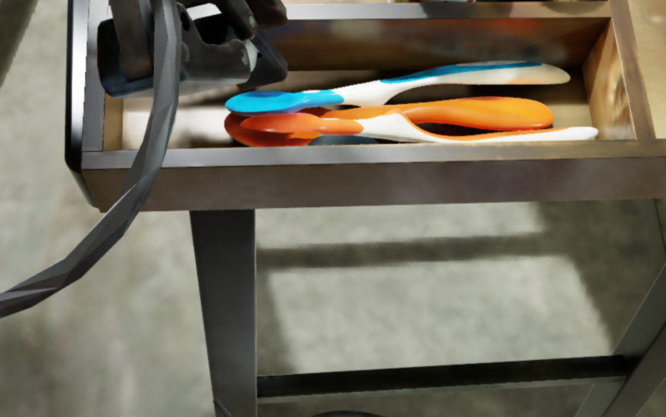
[request] For my depth test, please say which of the spot at pixel [71, 185] and the orange spoon at pixel [392, 122] is the farther object.
[reply] spot at pixel [71, 185]
[request] For my depth test, please say which of the baby spoon at pixel [520, 74] and the spot at pixel [165, 243] is the farther object.
[reply] spot at pixel [165, 243]
[request] For my depth test, please say which of the spot at pixel [238, 55] and the spot at pixel [335, 91] is the farther object.
[reply] spot at pixel [335, 91]
[request] For my depth test, please say which of the spot at pixel [38, 207] and the spot at pixel [367, 157] is the farther object.
[reply] spot at pixel [38, 207]
[request] How far away does the spot at pixel [277, 290] sit from the point where this was shot in millimetres?
[reply] 1114
[request] Please estimate how far the baby spoon at pixel [520, 74] lies from the orange spoon at pixel [392, 122]. Answer in millimetres.
[reply] 70
